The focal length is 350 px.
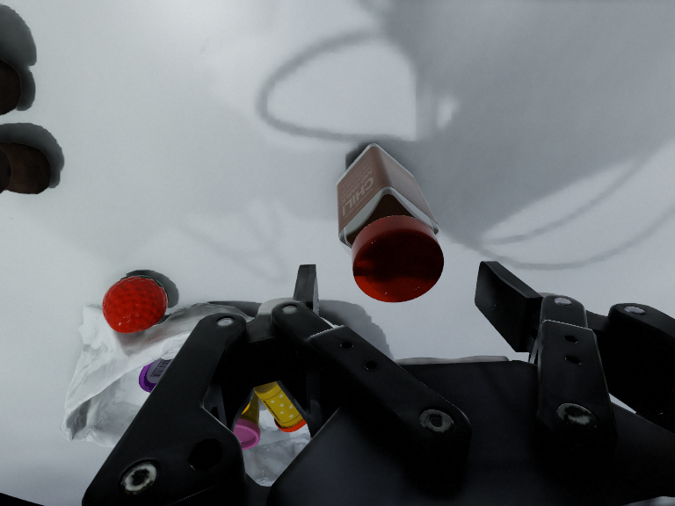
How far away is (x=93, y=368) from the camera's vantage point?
30.4cm

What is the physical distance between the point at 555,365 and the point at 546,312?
34 millimetres

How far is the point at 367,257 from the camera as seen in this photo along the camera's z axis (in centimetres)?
16.0

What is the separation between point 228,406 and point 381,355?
5.1 cm

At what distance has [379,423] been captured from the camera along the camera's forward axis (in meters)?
0.07

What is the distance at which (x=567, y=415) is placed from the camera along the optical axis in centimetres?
6.2

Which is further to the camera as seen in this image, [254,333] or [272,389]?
[272,389]

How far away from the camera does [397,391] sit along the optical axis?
0.222 ft

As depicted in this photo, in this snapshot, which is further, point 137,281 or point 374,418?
point 137,281

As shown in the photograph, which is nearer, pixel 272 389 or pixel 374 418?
pixel 374 418

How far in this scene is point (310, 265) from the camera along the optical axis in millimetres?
145

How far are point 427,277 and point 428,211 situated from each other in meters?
0.05

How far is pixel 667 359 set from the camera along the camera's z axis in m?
0.10

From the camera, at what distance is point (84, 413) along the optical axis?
0.33 metres

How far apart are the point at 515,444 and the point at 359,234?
0.382 ft

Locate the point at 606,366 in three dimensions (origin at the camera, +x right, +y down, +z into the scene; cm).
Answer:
(8.3, 3.5, 10.7)

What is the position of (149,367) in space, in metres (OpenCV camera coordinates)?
(-0.182, 0.111, 0.335)
